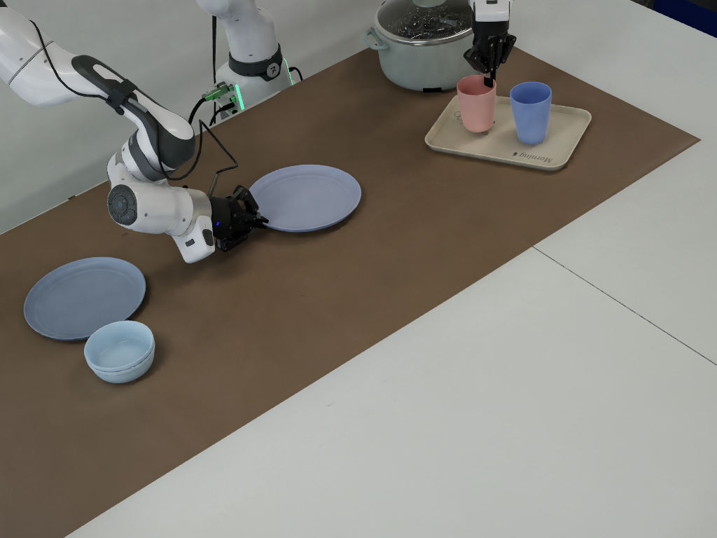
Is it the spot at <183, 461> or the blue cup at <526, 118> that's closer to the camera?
The spot at <183, 461>
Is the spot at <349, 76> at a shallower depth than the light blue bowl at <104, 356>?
Nope
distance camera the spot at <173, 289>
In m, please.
2.47 metres
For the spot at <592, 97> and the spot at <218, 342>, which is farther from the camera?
The spot at <592, 97>
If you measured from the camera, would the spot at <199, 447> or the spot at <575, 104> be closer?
The spot at <199, 447>
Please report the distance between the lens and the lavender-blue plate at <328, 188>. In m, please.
2.64 metres
